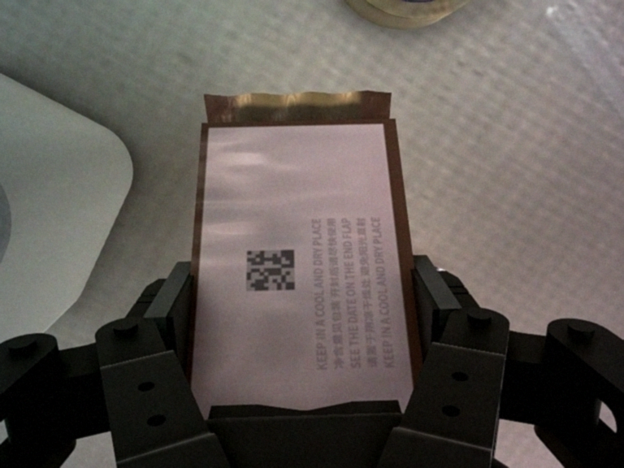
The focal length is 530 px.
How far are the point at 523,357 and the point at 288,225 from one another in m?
0.07

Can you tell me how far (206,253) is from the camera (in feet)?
0.47

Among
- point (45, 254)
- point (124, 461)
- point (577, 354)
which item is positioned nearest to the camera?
point (124, 461)

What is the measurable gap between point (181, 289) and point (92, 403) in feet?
0.11

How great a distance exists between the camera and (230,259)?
14.1 cm

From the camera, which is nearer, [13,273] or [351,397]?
[351,397]

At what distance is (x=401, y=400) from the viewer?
0.410 ft

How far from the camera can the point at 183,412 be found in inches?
2.99

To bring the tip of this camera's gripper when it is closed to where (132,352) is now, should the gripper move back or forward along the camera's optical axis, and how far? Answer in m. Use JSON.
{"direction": "back", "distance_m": 0.052}

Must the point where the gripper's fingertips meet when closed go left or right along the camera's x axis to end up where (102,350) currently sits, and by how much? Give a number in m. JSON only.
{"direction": "left", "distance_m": 0.038}

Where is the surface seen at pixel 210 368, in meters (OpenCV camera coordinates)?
(-0.024, 0.032, 0.128)

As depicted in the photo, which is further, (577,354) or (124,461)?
(577,354)

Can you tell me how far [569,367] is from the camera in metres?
0.10

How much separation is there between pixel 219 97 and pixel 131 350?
0.10 meters

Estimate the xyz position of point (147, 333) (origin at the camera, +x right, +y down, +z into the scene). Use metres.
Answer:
(-0.033, 0.020, 0.108)

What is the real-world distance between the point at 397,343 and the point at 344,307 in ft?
0.05

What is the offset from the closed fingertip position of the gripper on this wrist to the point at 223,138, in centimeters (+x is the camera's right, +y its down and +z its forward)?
(-2.4, -4.5, 0.5)

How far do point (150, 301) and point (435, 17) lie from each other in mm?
220

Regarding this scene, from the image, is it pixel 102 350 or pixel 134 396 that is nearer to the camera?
pixel 134 396

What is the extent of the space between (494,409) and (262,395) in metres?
0.06

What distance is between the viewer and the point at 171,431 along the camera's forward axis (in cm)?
7.2

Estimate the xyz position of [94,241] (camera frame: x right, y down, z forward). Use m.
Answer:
(-0.125, 0.004, 0.307)

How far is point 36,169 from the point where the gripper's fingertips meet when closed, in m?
0.12

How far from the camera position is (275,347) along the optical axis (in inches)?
5.14

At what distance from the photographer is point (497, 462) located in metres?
0.07

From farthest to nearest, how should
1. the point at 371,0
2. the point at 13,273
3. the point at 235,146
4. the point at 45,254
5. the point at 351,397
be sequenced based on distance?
the point at 371,0
the point at 45,254
the point at 13,273
the point at 235,146
the point at 351,397

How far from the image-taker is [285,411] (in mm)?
87
